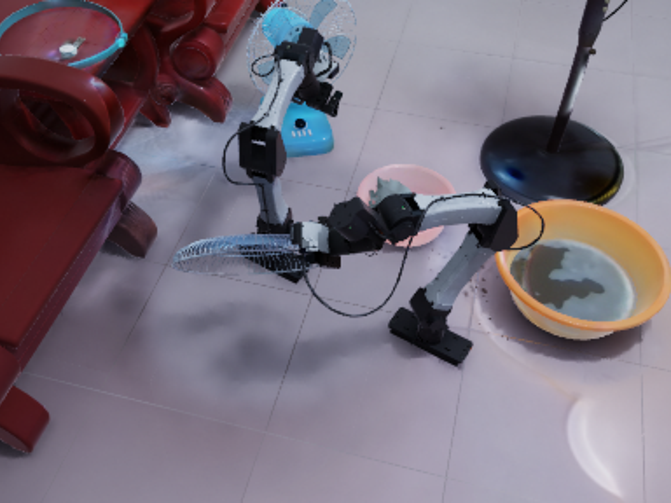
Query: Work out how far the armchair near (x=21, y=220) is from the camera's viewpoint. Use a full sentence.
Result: Along the camera's viewing axis, the armchair near (x=21, y=220) is 1.68 m out.
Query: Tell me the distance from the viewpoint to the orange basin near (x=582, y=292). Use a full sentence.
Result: The z-distance from the camera to the orange basin near (x=582, y=292) is 1.91 m.
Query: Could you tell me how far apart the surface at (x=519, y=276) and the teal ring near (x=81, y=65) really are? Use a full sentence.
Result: Taking depth into account, the surface at (x=519, y=276) and the teal ring near (x=81, y=65) are 1.22 m apart.
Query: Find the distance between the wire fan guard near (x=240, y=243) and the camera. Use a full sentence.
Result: The depth of the wire fan guard near (x=240, y=243) is 1.65 m.
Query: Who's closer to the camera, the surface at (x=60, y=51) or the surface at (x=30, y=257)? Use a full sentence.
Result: Between the surface at (x=60, y=51) and the surface at (x=30, y=257), the one that comes first in depth is the surface at (x=30, y=257).
